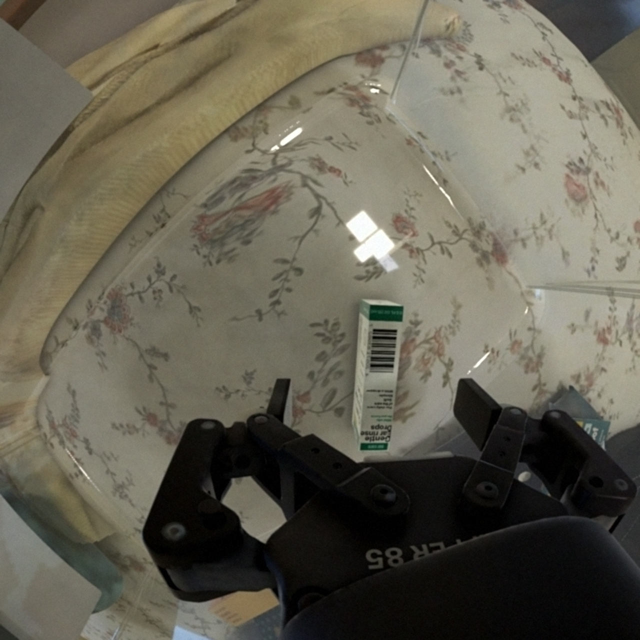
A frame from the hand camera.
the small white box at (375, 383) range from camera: 0.20 meters.
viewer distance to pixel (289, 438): 0.10 meters.
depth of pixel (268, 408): 0.12 meters.
